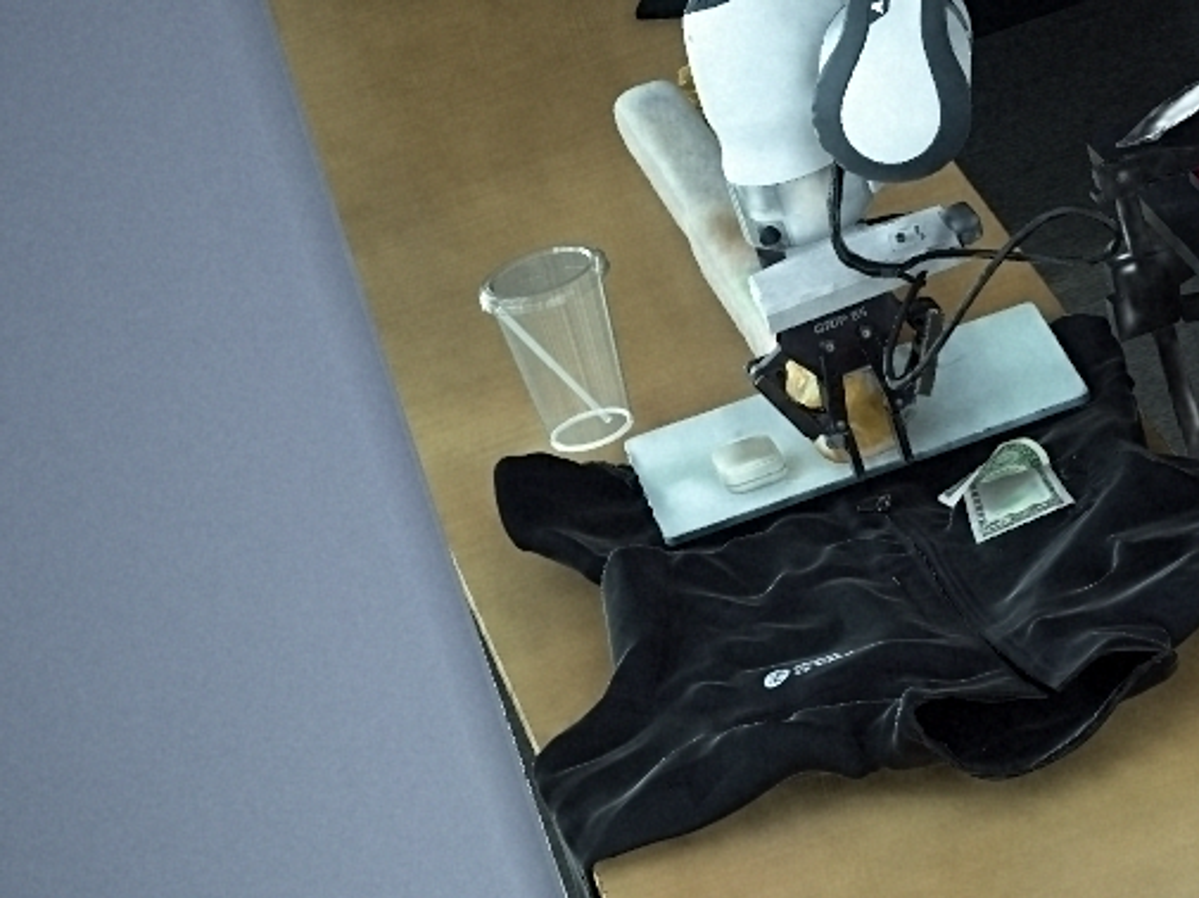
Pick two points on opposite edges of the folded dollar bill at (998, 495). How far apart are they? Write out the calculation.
Actual span: about 6.2 cm
Opposite edges: (969, 512), (1049, 466)
Span in pixels = sqrt((1049 - 969)^2 + (512 - 466)^2) = 92 px
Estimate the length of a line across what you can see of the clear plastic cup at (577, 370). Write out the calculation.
Actual span: about 6.8 cm
Opposite edges: (527, 386), (619, 357)
Span in pixels = sqrt((619 - 527)^2 + (386 - 357)^2) = 96 px
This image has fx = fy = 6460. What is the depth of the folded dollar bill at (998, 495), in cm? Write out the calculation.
Distance = focal length * actual span / span in pixels = 6460 * 6.2 / 92 = 435.3 cm
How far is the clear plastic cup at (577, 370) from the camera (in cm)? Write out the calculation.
Distance = focal length * actual span / span in pixels = 6460 * 6.8 / 96 = 457.6 cm
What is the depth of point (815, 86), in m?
4.056
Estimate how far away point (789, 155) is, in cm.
413.7
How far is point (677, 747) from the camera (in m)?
4.036
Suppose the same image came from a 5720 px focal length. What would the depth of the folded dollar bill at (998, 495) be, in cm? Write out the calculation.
Distance = focal length * actual span / span in pixels = 5720 * 6.2 / 92 = 385.5 cm
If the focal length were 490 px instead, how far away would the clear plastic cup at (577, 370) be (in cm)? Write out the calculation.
Distance = focal length * actual span / span in pixels = 490 * 6.8 / 96 = 34.7 cm
